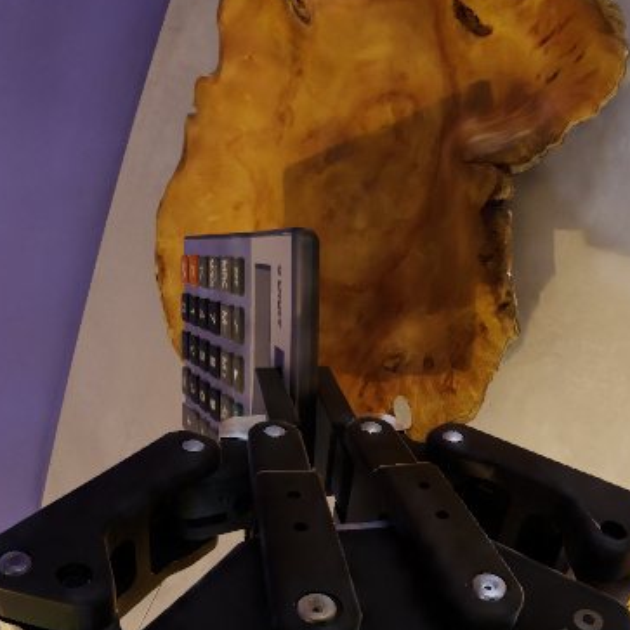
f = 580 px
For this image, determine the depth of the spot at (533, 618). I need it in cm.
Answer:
About 7.8 cm.
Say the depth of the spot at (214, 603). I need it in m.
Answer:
About 0.078 m.
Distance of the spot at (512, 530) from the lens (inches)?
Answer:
About 4.6 in.
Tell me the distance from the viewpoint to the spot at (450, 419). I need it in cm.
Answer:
About 23.5 cm.
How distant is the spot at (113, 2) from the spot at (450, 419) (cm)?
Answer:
About 39.1 cm.
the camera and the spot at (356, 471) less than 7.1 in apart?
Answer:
Yes.
